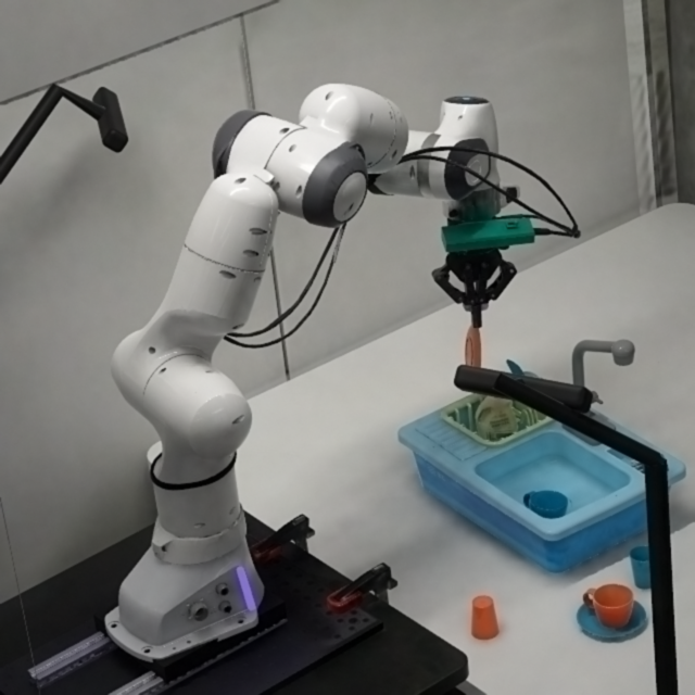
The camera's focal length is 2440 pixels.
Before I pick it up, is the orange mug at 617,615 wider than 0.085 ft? yep
